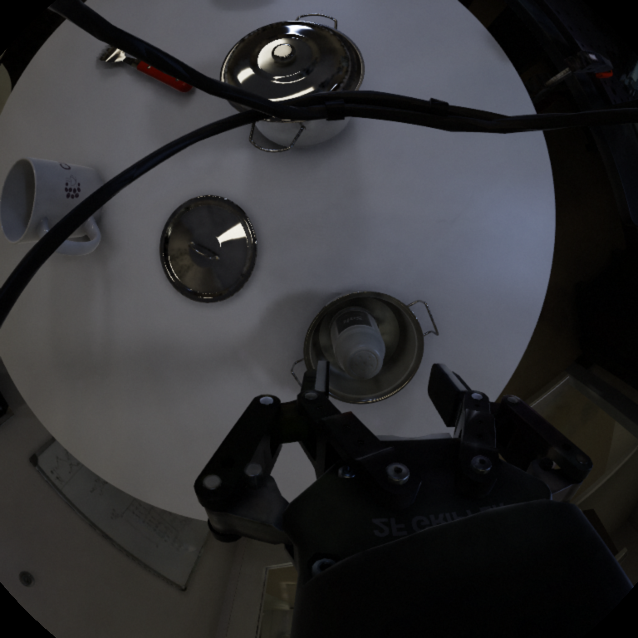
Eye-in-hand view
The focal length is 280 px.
**Would the grey cylinder at (354,356) be farther from the viewpoint than the silver lid at (203,250)? Format: JSON**
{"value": false}

**Quick one: depth of the surface at (240,485), in millimetres? Format: JSON**
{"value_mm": 70}

**what depth is the surface at (188,568) at
Measure in millimetres. Format: JSON**
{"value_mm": 887}

**How far off is the surface at (267,171) from whoever took this picture, in millimetres? Format: JSON**
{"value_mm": 224}

